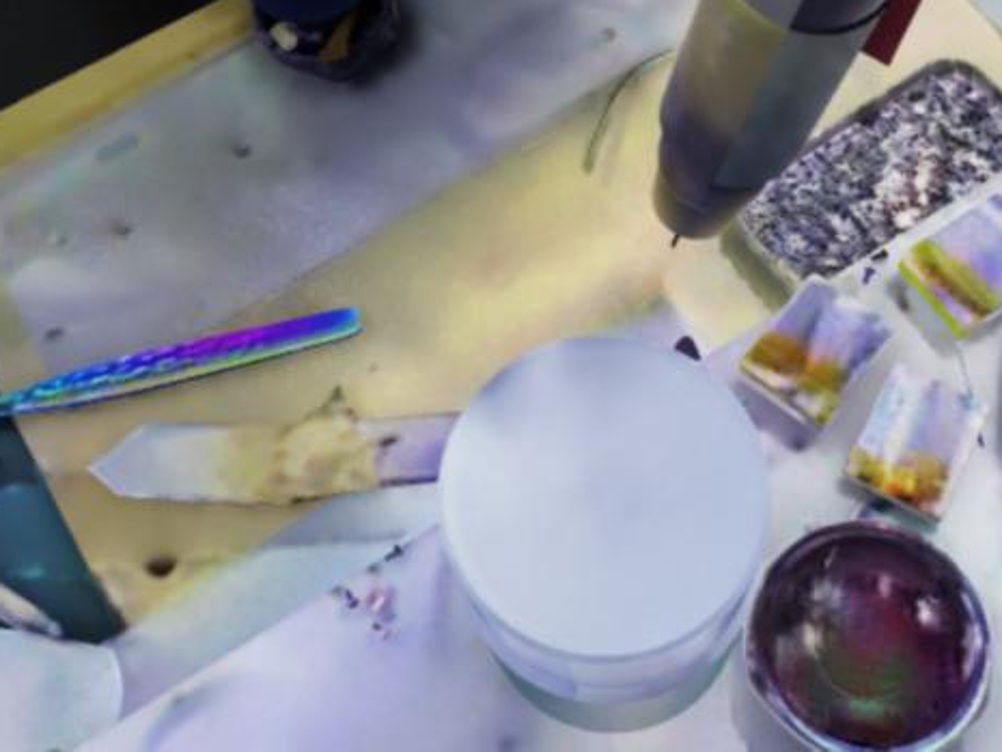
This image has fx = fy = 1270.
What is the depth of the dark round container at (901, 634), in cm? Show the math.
Real size ≈ 4.8 cm
Endpoints: (743, 634), (990, 634)
Apparent size = 990 − 743 = 247 px
Depth = focal length × real size ÷ apparent size = 1270 × 4.8 ÷ 247 = 24.7 cm
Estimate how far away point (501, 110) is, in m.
0.411
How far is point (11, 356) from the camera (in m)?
0.379
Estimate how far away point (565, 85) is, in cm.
41.4
